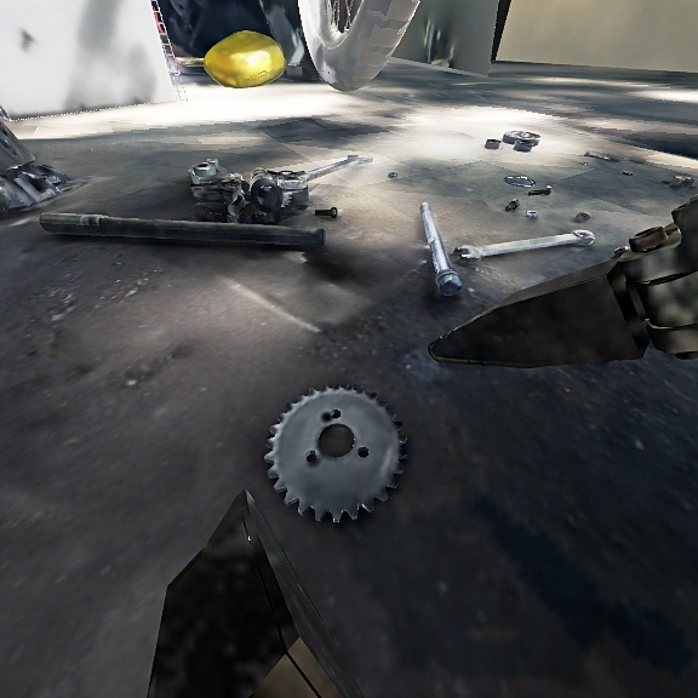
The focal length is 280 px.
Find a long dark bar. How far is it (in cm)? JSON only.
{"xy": [153, 229], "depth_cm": 24.6}
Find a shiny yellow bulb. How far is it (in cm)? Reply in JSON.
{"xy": [249, 55], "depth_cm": 109.1}
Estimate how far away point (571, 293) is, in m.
0.066
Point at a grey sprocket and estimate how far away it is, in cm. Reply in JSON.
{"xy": [301, 479], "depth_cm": 11.5}
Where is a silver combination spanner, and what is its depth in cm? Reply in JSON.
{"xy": [579, 236], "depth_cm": 26.6}
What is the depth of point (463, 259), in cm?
24.1
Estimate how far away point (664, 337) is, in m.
0.059
